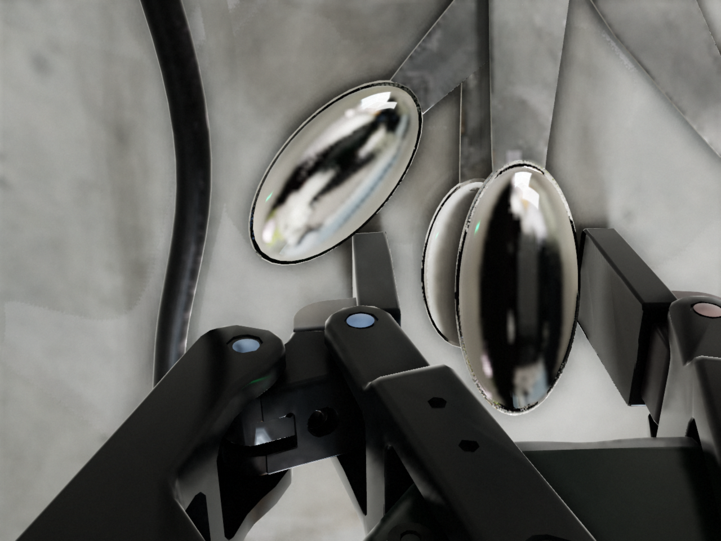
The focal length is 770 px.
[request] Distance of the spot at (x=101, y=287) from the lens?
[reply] 16.8 cm
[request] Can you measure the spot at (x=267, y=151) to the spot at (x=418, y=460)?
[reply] 8.8 cm
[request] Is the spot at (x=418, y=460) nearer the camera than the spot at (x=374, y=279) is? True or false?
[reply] true
